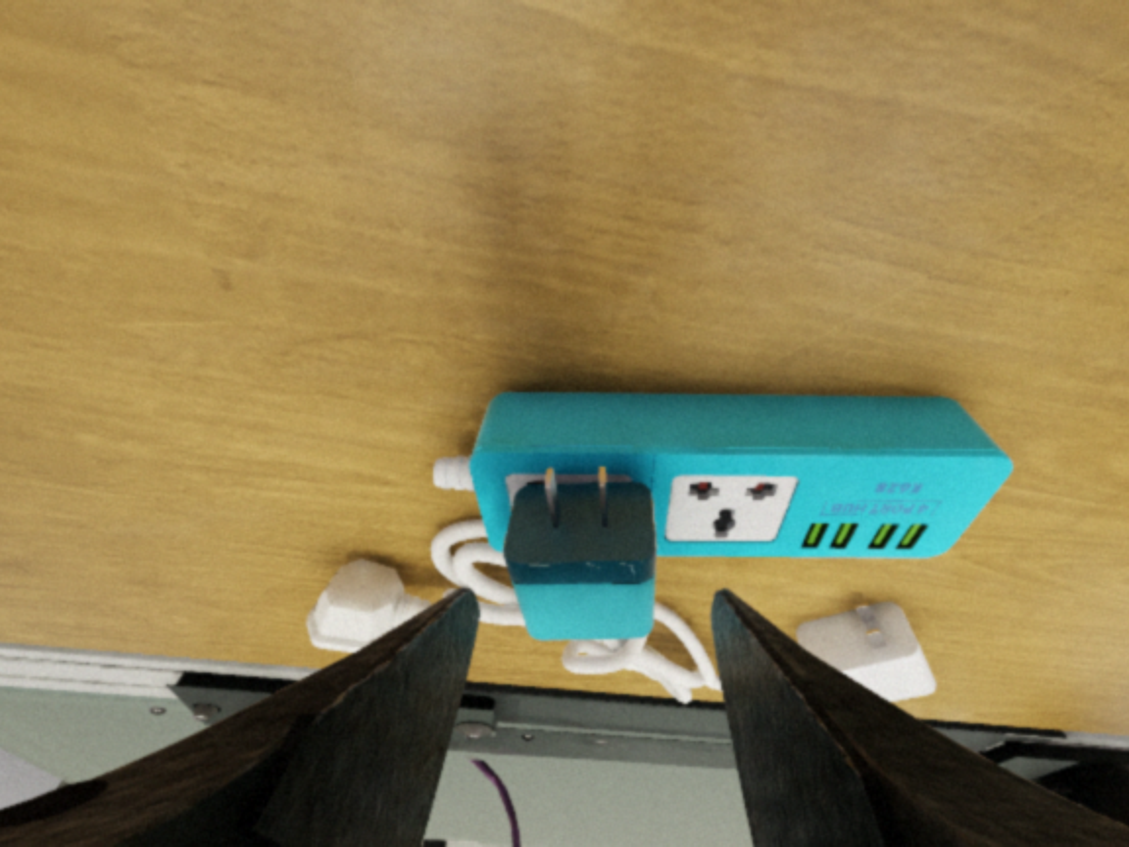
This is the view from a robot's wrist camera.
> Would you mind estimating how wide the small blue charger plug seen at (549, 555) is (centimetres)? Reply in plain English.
To fit around the small blue charger plug seen at (549, 555), the fingers should spread 3.7 cm.
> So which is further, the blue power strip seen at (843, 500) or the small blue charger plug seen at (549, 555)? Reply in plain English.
Comparing the blue power strip seen at (843, 500) with the small blue charger plug seen at (549, 555), the object at greater depth is the blue power strip.
